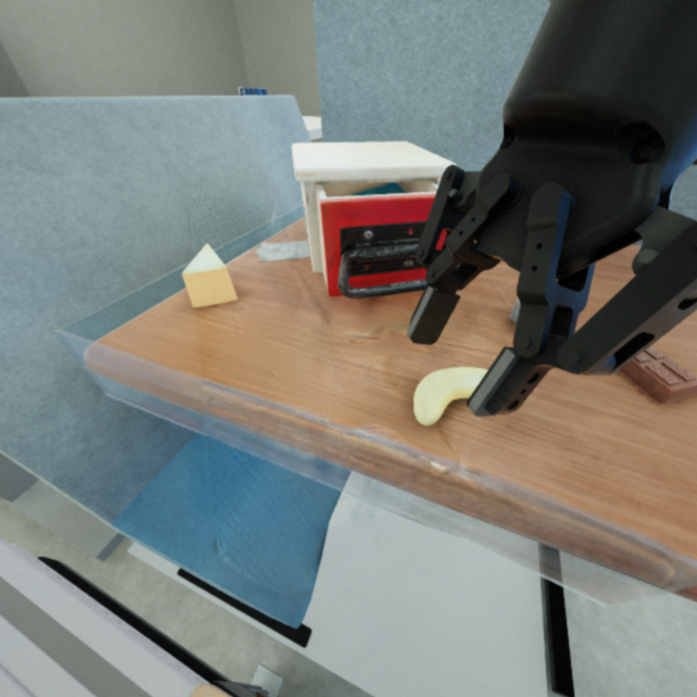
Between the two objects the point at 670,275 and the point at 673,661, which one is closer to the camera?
the point at 670,275

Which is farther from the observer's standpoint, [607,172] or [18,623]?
[18,623]

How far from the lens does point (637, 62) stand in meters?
0.07

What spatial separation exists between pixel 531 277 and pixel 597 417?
12.2 cm

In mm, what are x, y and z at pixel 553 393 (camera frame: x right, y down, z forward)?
(137, 27, 187)

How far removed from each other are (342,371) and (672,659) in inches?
35.35

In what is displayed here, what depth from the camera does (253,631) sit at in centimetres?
64.3

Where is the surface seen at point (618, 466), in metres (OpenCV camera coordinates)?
(0.145, 0.061, 0.151)

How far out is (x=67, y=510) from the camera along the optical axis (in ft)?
2.61

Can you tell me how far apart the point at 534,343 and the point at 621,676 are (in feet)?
2.77

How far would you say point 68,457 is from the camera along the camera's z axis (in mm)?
302

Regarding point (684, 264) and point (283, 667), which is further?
point (283, 667)

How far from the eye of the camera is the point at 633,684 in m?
0.54

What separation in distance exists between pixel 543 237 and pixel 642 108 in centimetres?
4.4

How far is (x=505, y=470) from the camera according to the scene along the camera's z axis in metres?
0.15

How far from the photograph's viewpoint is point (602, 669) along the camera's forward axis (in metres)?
0.56

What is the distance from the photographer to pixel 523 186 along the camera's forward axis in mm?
121
